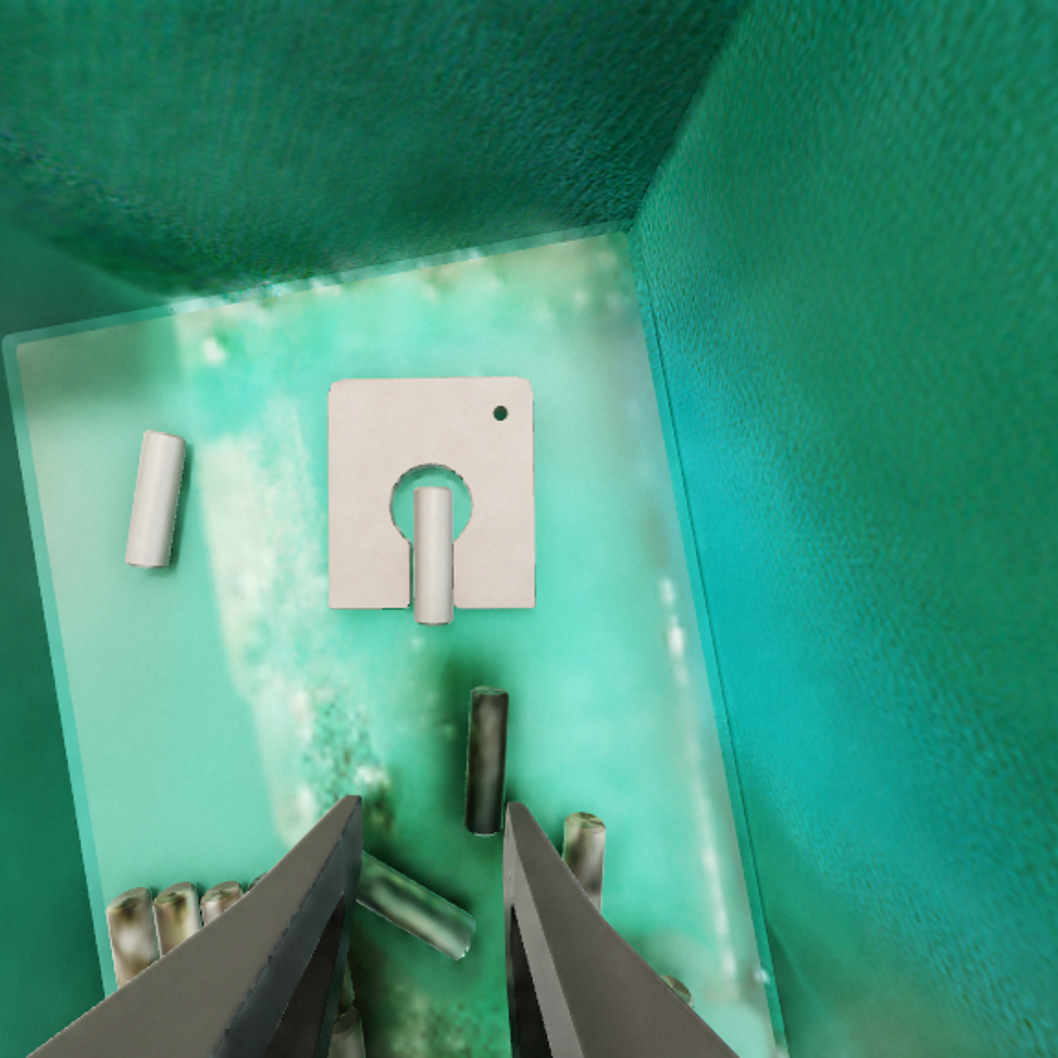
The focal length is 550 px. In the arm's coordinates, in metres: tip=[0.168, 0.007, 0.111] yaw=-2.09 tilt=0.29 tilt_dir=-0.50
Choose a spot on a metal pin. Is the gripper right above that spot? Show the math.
Metal pin: pixel (489, 700)
Spot straight below the gripper: (443, 743)
Gap right in the image ≈ 0.010 m
Gap up in the image ≈ 0.014 m
Image right, in the arm's axes = (cos(yaw), sin(yaw)) = (cos(-2.09), sin(-2.09)) = (-0.496, -0.868)
Image up, in the arm's axes = (-sin(yaw), cos(yaw)) = (0.868, -0.496)
Move = gap right · image right + gap up · image up = 0.010 · (-0.496, -0.868) + 0.014 · (0.868, -0.496) = (0.007, -0.016) m
Goal = tip + move = (0.168, 0.007) + (0.007, -0.016) = (0.175, -0.009) m
Length of the move = √(0.007² + (-0.016)²) = 0.017 m
Lined up (within 0.02 m)? 0.017 < 0.02, so yes
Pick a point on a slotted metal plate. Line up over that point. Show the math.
Slotted metal plate: pixel (408, 430)
Spot straight below the gripper: (443, 743)
Gap right in the image ≈ -0.011 m
Gap up in the image ≈ 0.078 m
Image right, in the arm's axes = (cos(yaw), sin(yaw)) = (cos(-2.09), sin(-2.09)) = (-0.496, -0.868)
Image up, in the arm's axes = (-sin(yaw), cos(yaw)) = (0.868, -0.496)
Move = gap right · image right + gap up · image up = -0.011 · (-0.496, -0.868) + 0.078 · (0.868, -0.496) = (0.073, -0.029) m
Goal = tip + move = (0.168, 0.007) + (0.073, -0.029) = (0.241, -0.022) m
Length of the move = √(0.073² + (-0.029)²) = 0.079 m
Lined up to begin with (within 0.02 m)? 0.079 ≥ 0.02, so no
